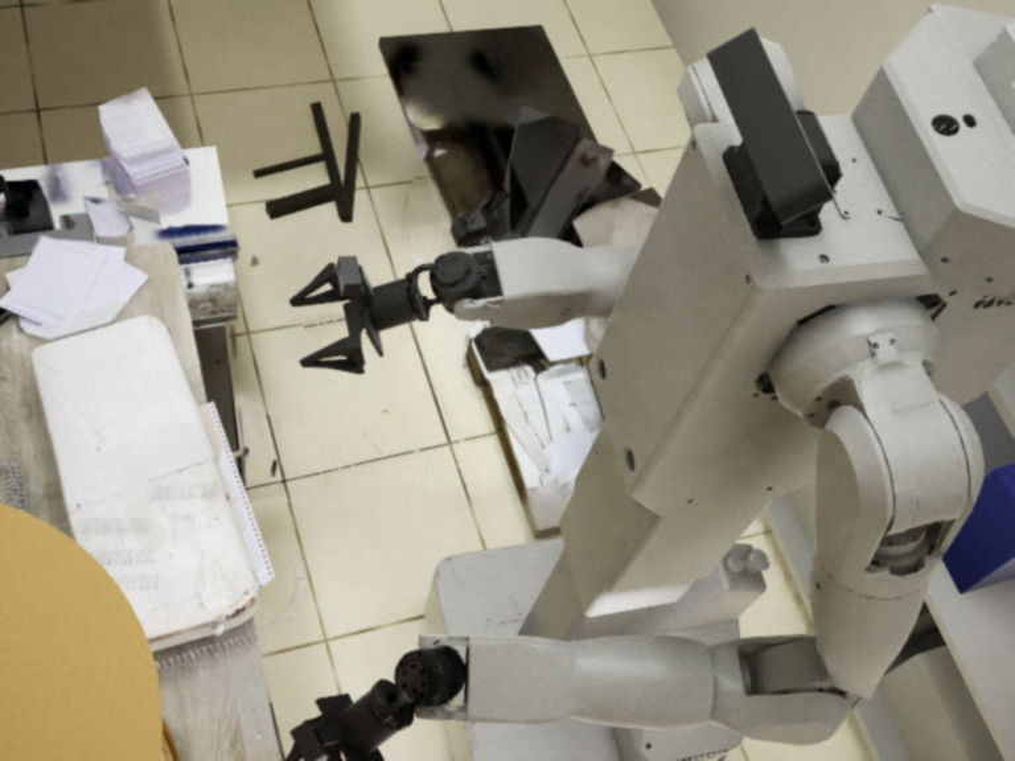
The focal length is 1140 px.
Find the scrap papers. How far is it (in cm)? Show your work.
Location: (554, 404)
Endpoints: (534, 442), (596, 412)
Apparent span = √((596 − 534)² + (442 − 412)²) = 69 px
True span ≈ 16.0 cm
Depth = focal length × true span / apparent span = 1140 × 16.0 / 69 = 264.3 cm
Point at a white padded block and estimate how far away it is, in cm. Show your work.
Location: (105, 457)
Endpoints: (66, 512), (216, 460)
Apparent span = √((216 − 66)² + (512 − 460)²) = 159 px
True span ≈ 19.5 cm
Depth = focal length × true span / apparent span = 1140 × 19.5 / 159 = 139.8 cm
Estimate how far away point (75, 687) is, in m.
1.018
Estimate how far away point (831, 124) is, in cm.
105.4
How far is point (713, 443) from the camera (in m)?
1.211
